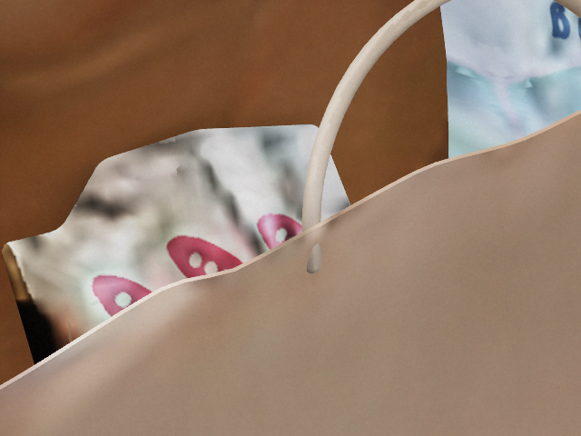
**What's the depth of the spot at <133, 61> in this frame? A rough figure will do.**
Around 0.56 m

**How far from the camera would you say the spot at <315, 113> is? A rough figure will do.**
Around 0.62 m

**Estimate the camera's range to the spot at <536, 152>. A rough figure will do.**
Around 0.41 m

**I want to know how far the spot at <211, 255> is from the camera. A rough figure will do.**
Around 0.59 m

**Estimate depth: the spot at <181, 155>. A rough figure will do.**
Around 0.59 m

